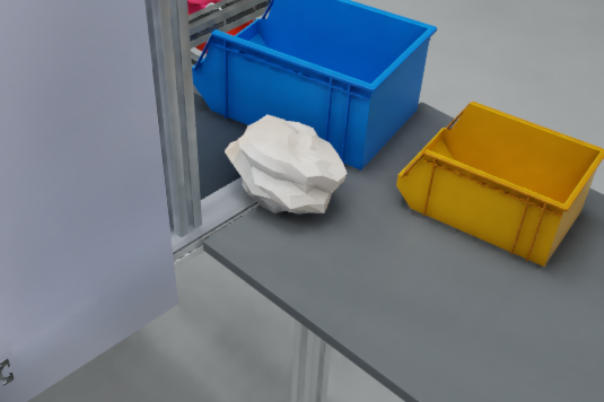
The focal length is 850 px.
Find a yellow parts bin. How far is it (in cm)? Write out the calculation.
Pixel: (528, 163)
Endpoints: (426, 145), (581, 211)
Size in the image = sqrt((581 - 426)^2 + (211 - 145)^2) = 168 px
Actual size: about 17.3 cm
Distance from the camera = focal length * actual size / size in the image = 850 * 17.3 / 168 = 87.5 cm
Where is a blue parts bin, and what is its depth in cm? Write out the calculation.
Pixel: (316, 59)
Endpoints: (235, 35), (417, 105)
Size in the image = sqrt((417 - 235)^2 + (105 - 35)^2) = 195 px
Actual size: about 24.3 cm
Distance from the camera = focal length * actual size / size in the image = 850 * 24.3 / 195 = 105.9 cm
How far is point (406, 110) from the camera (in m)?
0.985
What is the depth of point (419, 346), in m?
0.754
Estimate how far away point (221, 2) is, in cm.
114.0
